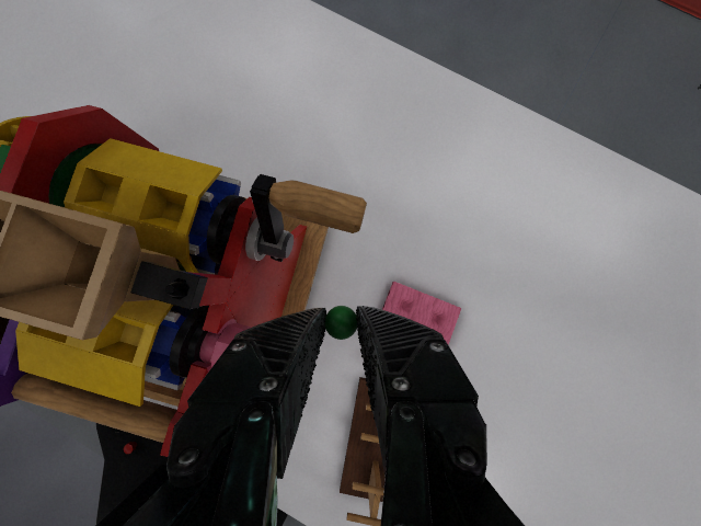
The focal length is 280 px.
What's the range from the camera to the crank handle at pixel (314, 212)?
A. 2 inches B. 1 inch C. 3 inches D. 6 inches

D

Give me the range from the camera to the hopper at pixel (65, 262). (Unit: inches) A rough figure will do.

5 inches

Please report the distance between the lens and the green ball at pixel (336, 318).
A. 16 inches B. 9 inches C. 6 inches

C

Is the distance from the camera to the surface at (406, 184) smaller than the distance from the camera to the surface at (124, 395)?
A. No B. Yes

A

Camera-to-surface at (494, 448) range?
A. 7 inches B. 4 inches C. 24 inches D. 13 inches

D

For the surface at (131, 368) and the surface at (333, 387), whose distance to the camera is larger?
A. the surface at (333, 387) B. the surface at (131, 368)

A

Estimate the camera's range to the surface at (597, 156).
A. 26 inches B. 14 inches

B

